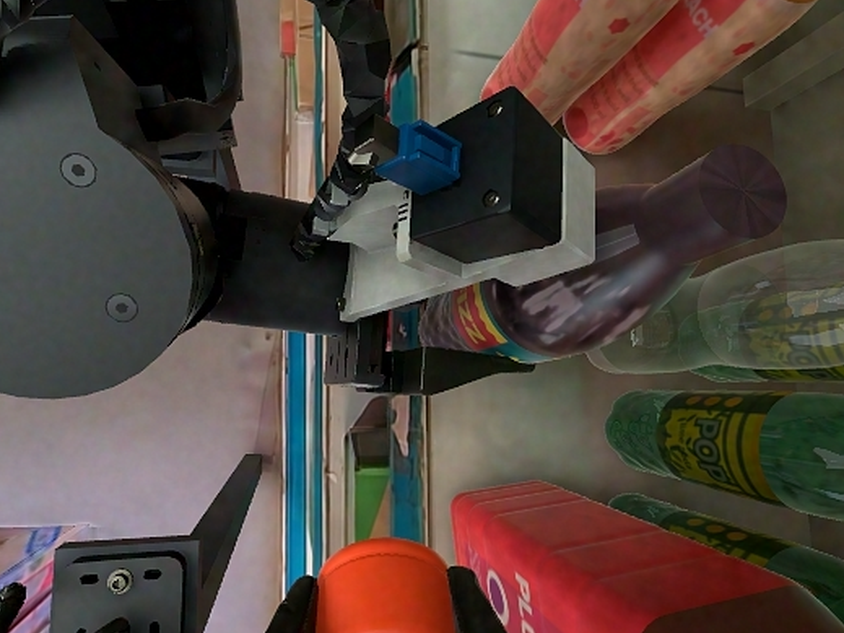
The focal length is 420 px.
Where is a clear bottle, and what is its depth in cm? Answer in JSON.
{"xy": [809, 309], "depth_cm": 19.4}
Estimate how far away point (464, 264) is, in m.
0.125
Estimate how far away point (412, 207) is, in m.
0.110
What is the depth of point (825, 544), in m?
0.367
